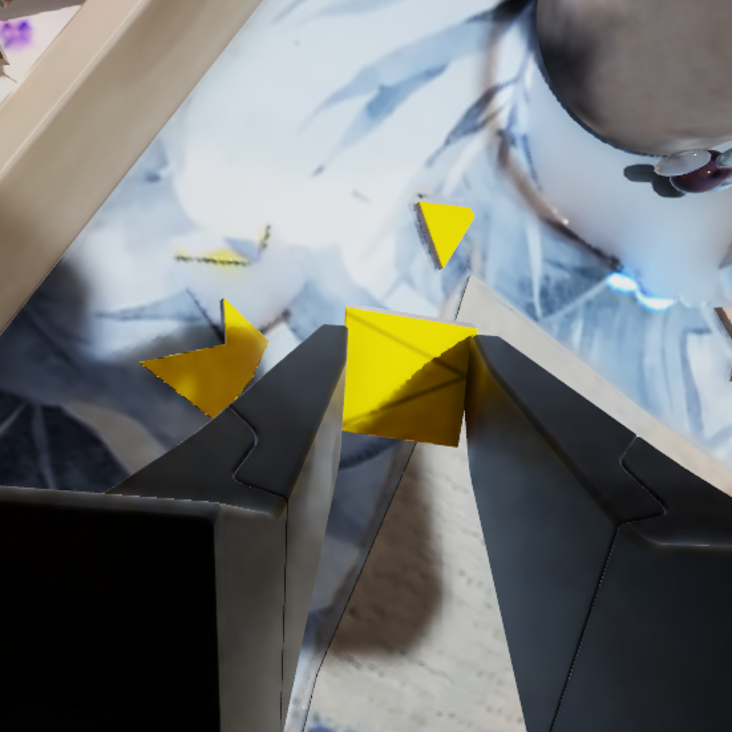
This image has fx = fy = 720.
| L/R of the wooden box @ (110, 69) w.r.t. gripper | Left |
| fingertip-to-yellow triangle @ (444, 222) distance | 5 inches |
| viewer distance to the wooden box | 5 inches |
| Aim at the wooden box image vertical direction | Up |
